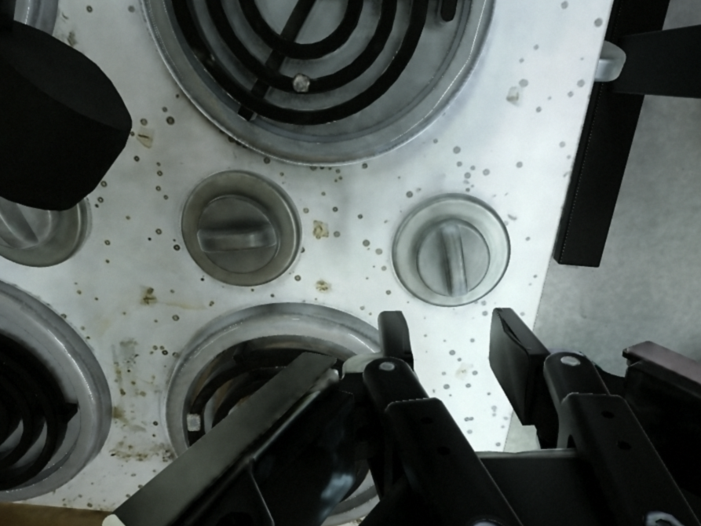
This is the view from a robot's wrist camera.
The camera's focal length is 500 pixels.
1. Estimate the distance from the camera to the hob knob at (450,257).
20.7 centimetres
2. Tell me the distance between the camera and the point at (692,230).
78.9 centimetres
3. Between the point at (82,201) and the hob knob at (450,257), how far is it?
16.4 centimetres
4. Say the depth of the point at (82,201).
22.7 centimetres
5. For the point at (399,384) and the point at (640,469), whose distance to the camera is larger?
The point at (399,384)
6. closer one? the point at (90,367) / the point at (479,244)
The point at (479,244)
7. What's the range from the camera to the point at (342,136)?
20.5 centimetres
